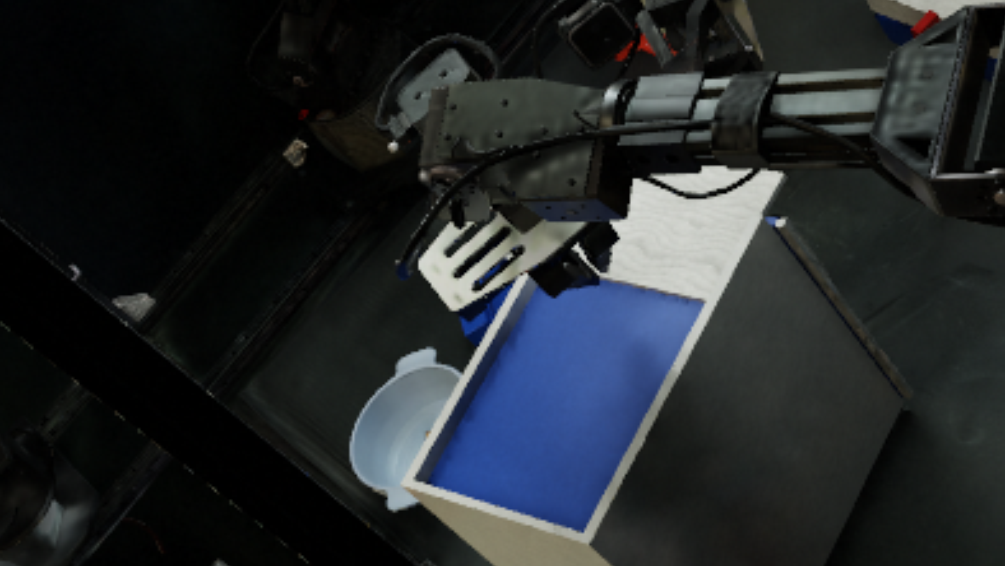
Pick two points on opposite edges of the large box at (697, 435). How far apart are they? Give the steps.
Physical size: about 28.0 cm
Opposite edges: (494, 320), (846, 520)
Size in the image = sqrt((846 - 494)^2 + (520 - 320)^2) = 405 px
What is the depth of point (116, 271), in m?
1.906
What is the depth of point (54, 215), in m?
1.842
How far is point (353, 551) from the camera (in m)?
0.578
